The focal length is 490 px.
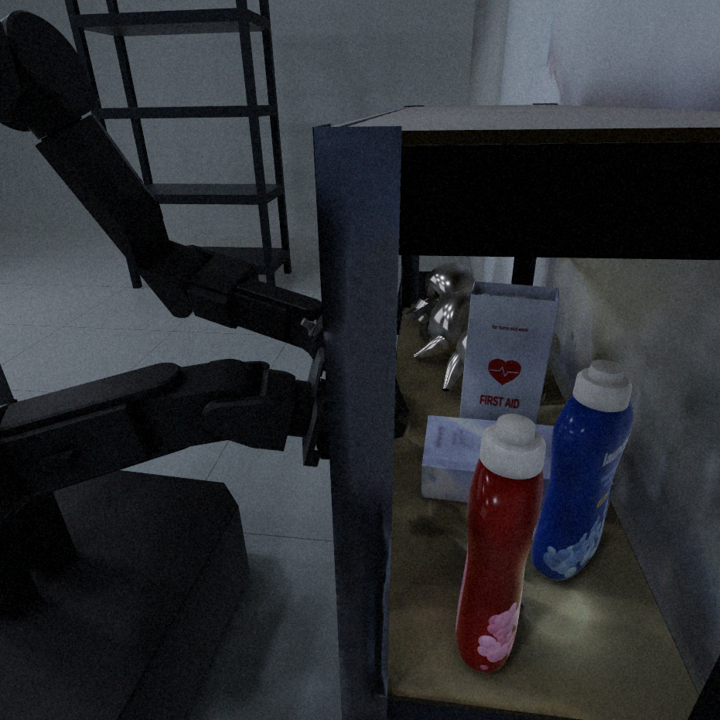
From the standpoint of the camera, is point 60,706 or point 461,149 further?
point 60,706

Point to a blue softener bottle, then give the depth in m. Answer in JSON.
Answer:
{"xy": [577, 485], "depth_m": 0.455}

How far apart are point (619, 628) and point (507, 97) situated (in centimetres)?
180.7

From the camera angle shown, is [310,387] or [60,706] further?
[60,706]

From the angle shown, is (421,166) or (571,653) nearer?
(421,166)

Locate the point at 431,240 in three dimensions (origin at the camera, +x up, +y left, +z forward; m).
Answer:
(0.059, -0.035, 0.240)

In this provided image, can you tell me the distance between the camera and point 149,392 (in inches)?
17.54

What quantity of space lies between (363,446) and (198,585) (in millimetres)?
776

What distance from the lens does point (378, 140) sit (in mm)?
220

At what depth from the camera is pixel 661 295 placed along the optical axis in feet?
1.969

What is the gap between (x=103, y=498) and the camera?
3.614ft

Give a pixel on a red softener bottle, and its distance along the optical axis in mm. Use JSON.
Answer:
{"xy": [499, 527], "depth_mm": 351}

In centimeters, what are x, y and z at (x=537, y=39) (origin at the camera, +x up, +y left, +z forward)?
(87.8, -48.5, 132.2)

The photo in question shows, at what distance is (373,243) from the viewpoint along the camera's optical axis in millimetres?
243

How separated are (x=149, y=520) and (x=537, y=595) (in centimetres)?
82.7

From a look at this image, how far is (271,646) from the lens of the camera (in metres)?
1.044

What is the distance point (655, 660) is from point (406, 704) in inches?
8.83

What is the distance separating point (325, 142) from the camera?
0.734 ft

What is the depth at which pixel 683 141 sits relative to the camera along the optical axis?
20.6 centimetres
